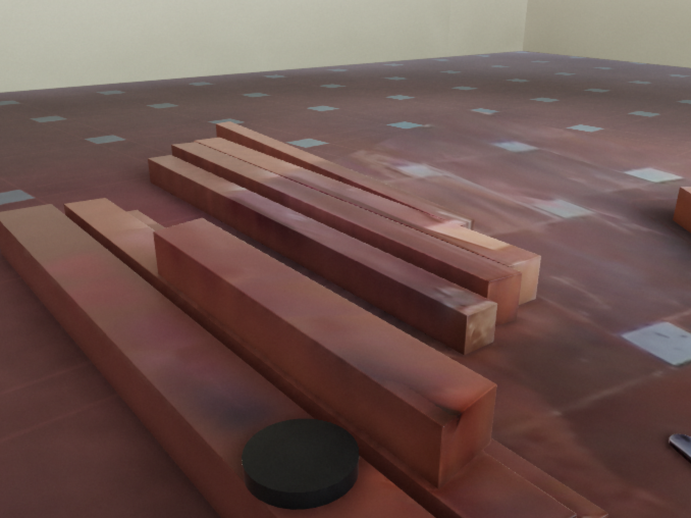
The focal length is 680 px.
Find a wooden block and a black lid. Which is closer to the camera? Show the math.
Wooden block: at (422, 300), depth ≈ 67.7 cm
Black lid: at (290, 480), depth ≈ 38.3 cm
Comparison: 38.3 < 67.7
Closer to the camera: black lid
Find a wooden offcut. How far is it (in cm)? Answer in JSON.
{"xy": [443, 396], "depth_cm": 40.5}
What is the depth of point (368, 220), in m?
0.84
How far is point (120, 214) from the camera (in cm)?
84.7
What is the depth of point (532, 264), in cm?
74.1
